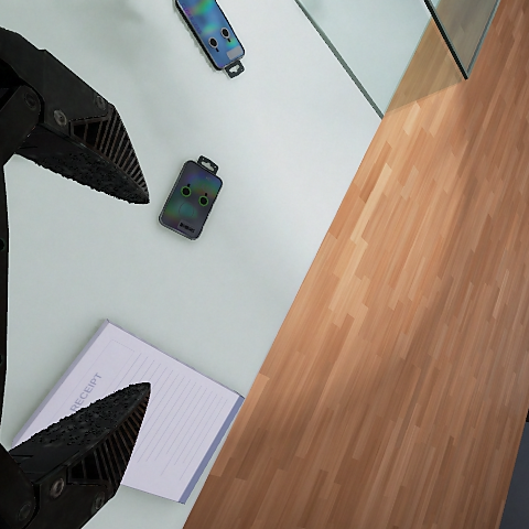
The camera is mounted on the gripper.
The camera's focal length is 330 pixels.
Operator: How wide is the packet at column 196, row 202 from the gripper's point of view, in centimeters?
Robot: 5.6 cm
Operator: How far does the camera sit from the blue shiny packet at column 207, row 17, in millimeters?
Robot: 422 mm
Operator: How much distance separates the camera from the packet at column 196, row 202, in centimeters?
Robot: 42.2 cm
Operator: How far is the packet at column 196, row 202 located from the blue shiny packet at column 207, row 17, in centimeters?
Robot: 23.9 cm
